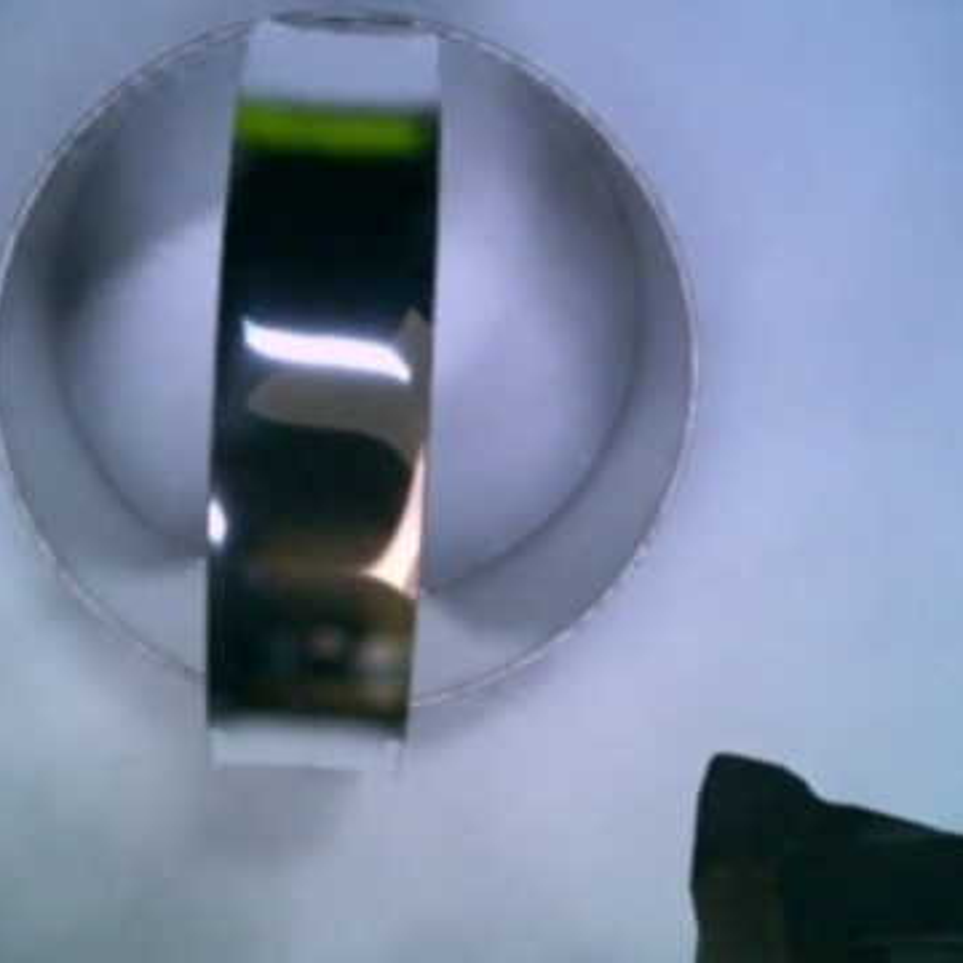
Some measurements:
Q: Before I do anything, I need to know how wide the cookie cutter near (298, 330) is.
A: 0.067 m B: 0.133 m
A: A
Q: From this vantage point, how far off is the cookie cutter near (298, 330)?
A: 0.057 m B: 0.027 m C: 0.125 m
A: C
